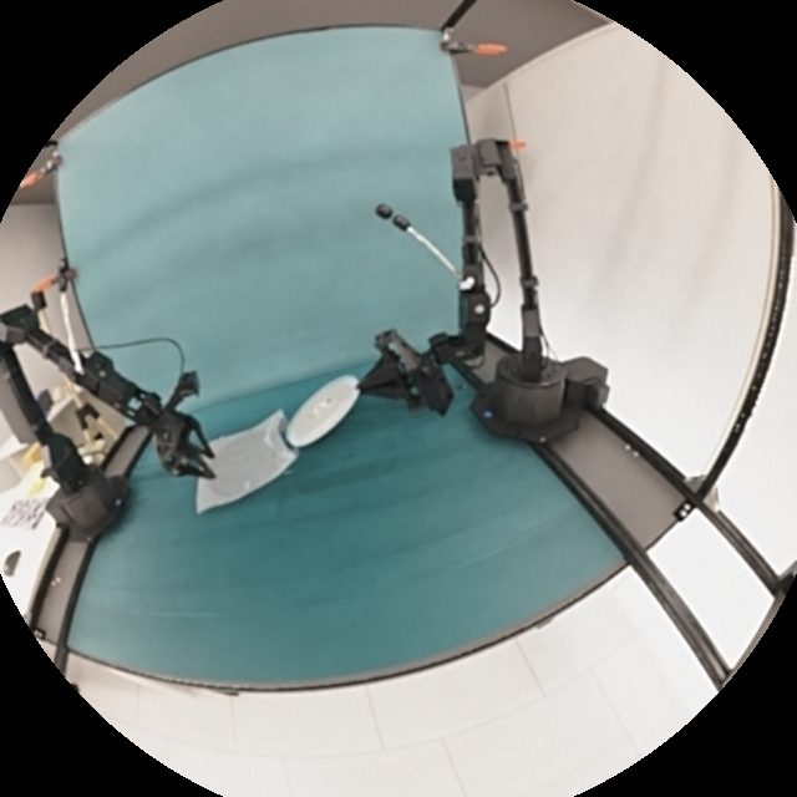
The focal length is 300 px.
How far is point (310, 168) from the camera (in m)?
0.550
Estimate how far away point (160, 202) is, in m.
0.466
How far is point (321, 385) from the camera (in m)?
0.753
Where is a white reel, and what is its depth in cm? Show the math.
Location: (329, 411)
Opposite edges: (290, 443), (354, 378)
Apparent size = √((354 - 290)² + (443 - 378)²) = 91 px
True size ≈ 17.3 cm
Distance from the camera = focal length · true size / apparent size = 300 · 17.3 / 91 = 57.0 cm
